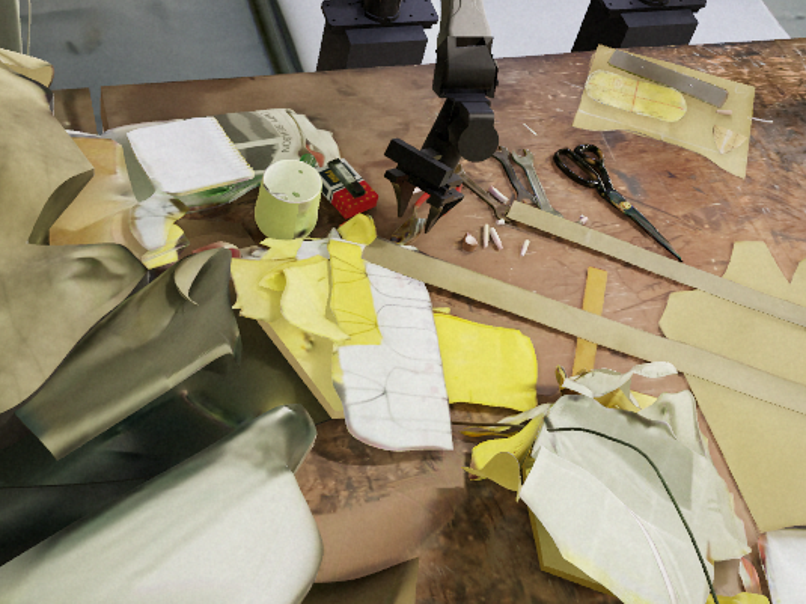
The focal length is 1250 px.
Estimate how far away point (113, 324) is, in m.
1.608
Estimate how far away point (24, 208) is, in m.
1.708
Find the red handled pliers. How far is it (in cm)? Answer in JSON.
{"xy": [403, 238], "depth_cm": 184.3}
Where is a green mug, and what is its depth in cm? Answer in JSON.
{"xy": [297, 173], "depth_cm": 183.7}
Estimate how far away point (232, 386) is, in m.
1.656
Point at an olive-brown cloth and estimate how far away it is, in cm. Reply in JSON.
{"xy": [157, 338], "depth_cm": 161.5}
